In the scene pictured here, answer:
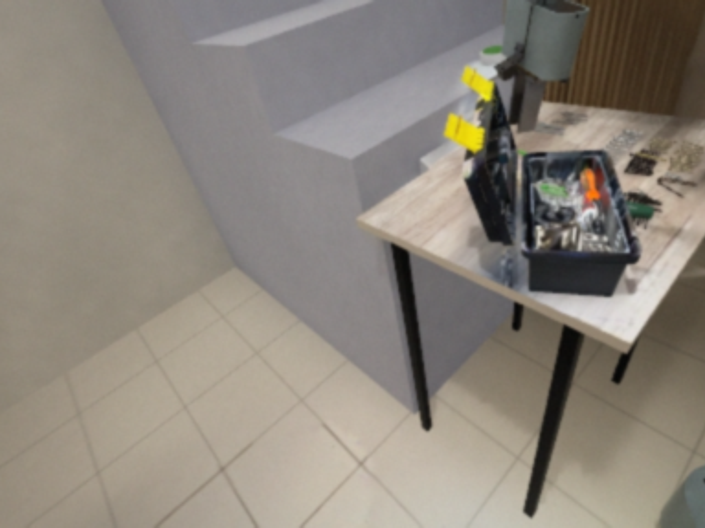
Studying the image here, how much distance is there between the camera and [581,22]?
0.50 meters

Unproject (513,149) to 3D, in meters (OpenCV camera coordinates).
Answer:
(0.260, -0.181, 0.613)

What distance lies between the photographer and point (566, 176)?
0.60 m

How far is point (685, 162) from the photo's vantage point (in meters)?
0.63

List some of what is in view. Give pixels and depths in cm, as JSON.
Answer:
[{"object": "black tool case", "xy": [586, 279], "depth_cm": 45.3}]

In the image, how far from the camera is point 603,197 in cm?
52.5

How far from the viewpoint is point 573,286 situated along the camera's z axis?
18.38 inches

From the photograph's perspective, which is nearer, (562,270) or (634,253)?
(634,253)

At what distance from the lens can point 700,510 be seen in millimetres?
611

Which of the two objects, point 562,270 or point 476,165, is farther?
point 562,270

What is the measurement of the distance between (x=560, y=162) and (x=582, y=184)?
1.93 inches

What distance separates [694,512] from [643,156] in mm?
585

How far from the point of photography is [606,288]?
45.4cm

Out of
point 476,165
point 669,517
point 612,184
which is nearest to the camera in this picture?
point 476,165

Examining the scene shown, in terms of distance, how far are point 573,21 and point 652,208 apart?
278mm

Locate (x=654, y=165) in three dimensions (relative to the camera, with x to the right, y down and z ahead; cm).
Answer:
(51.0, -16.4, 64.2)

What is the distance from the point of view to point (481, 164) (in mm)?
396

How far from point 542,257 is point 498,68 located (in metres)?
0.33
